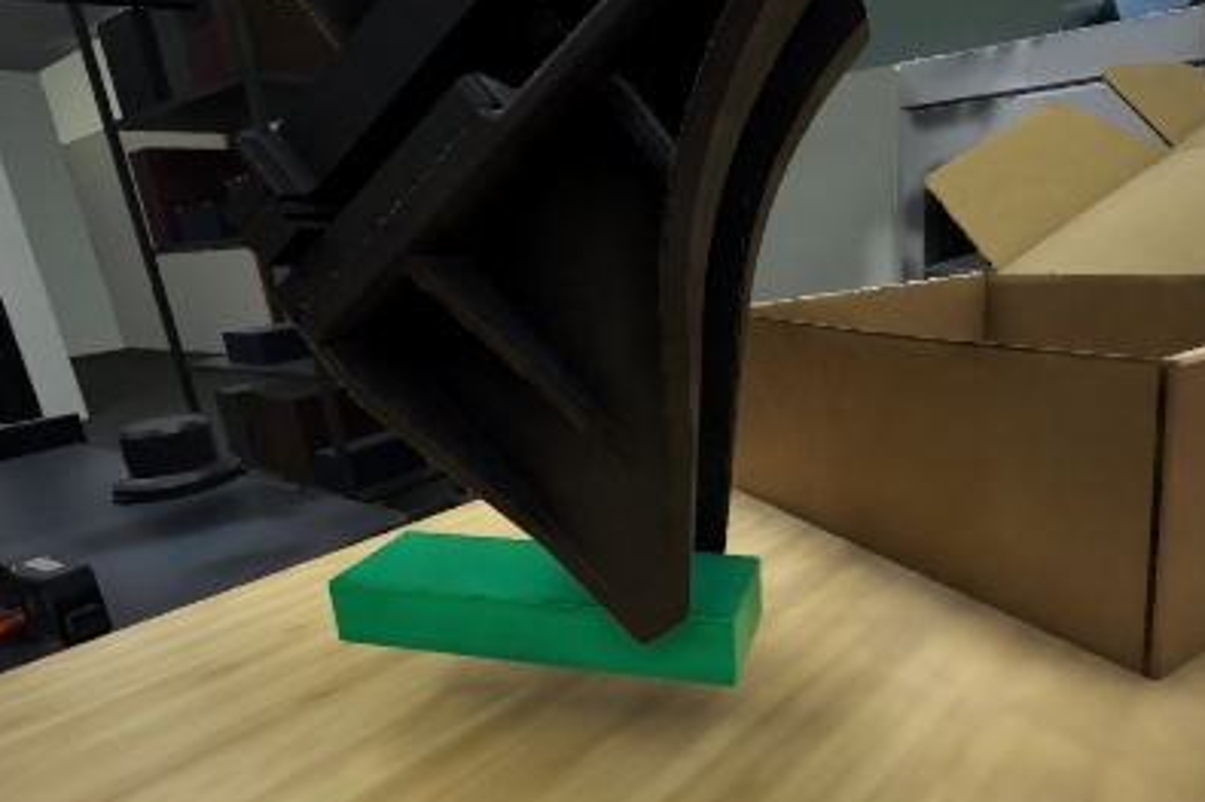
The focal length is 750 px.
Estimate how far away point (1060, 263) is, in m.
0.33
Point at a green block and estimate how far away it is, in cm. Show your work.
Position in the image: (523, 583)
Opposite edges: (329, 589), (759, 622)
Apparent size = √((759 - 329)² + (622 - 589)²) = 431 px
True size ≈ 9.2 cm
Distance = focal length × true size / apparent size = 750 × 9.2 / 431 = 16.0 cm
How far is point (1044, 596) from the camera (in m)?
0.18
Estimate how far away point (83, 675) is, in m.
0.21
